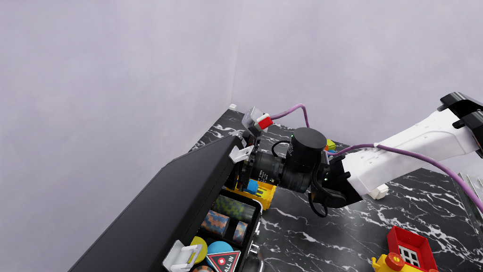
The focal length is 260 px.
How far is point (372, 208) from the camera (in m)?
0.610
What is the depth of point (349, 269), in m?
0.478
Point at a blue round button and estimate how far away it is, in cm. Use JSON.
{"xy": [216, 249], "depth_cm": 45.0}
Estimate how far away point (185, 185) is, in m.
0.374
